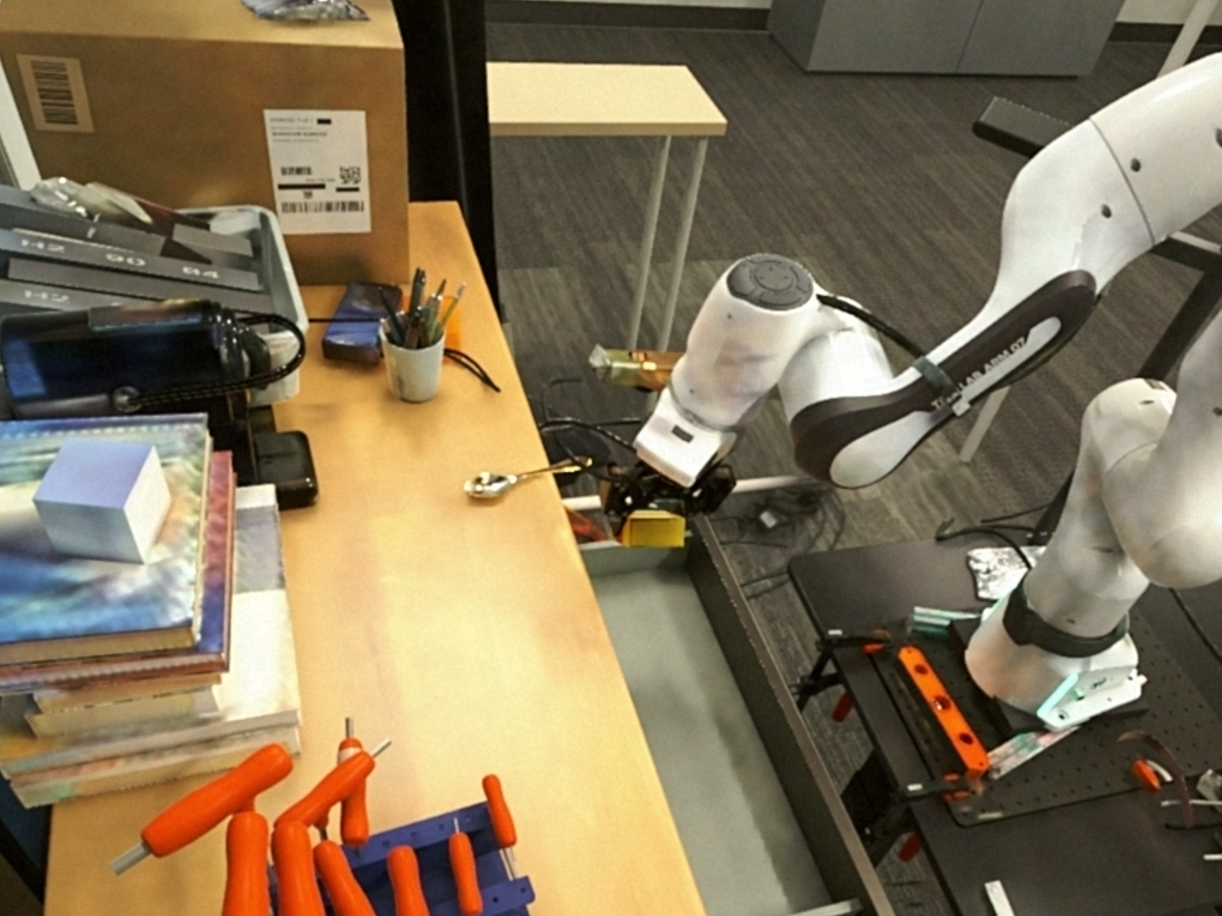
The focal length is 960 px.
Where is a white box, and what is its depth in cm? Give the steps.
Position in the image: (100, 519)
Endpoints: (34, 493), (169, 507)
Size in pixels = √((169 − 34)² + (507 − 493)²) = 136 px
True size ≈ 10.1 cm
Distance = focal length × true size / size in pixels = 960 × 10.1 / 136 = 71.3 cm
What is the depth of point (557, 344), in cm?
287.4
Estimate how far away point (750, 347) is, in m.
0.786
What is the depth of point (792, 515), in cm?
252.4
